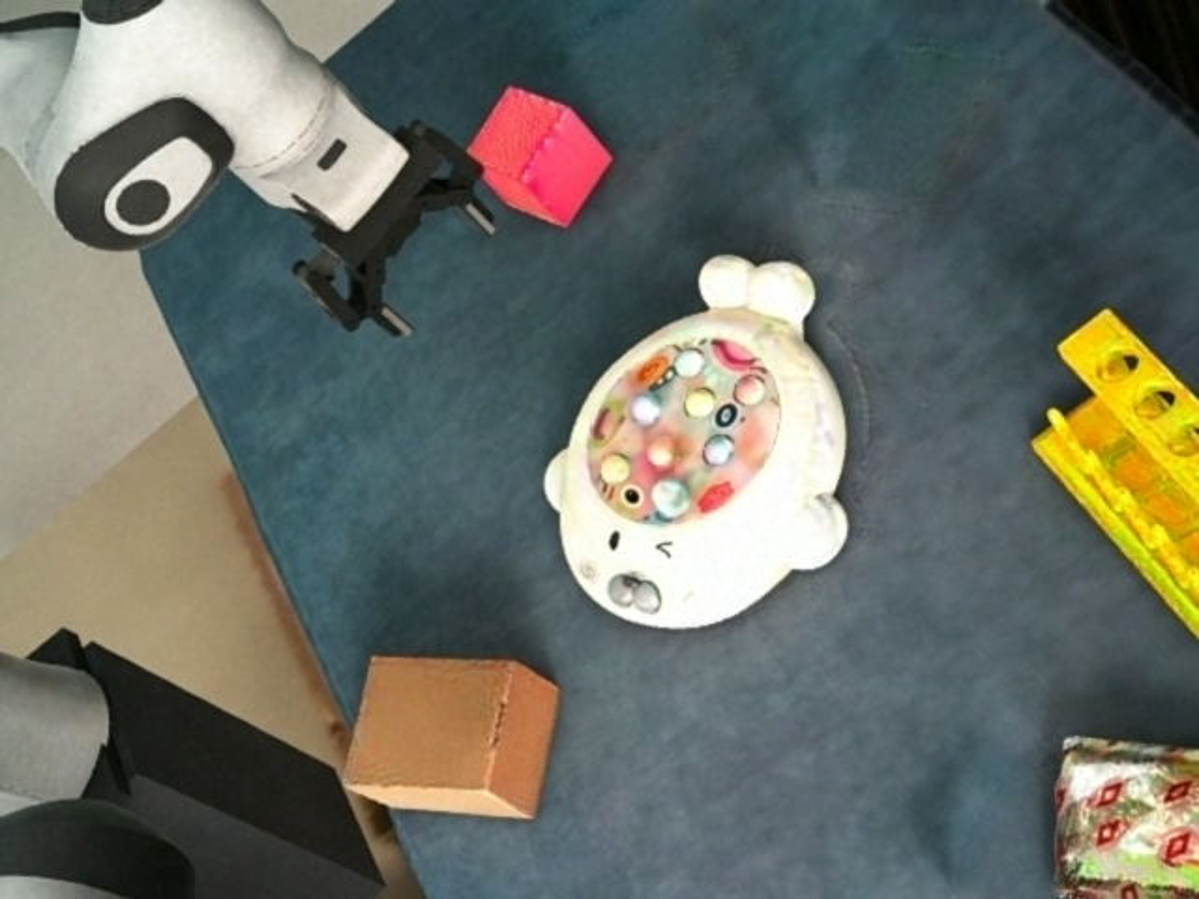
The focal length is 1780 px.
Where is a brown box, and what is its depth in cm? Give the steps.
Position in the image: (491, 746)
Edges: (356, 725), (550, 741)
Span in pixels = √((550 − 356)² + (741 − 725)²) = 195 px
True span ≈ 13.1 cm
Depth = focal length × true span ÷ span in pixels = 1780 × 13.1 ÷ 195 = 119.6 cm
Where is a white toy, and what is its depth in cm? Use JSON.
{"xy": [712, 491], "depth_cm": 115.0}
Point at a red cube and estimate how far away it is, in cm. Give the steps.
Position in the image: (557, 171)
Edges: (487, 121), (589, 189)
Span in pixels = √((589 − 487)² + (189 − 121)²) = 123 px
True span ≈ 9.5 cm
Depth = focal length × true span ÷ span in pixels = 1780 × 9.5 ÷ 123 = 137.5 cm
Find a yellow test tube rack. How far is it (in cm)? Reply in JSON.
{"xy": [1132, 469], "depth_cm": 106.2}
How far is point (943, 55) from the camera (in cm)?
128.6
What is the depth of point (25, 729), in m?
1.30
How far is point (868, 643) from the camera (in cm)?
110.3
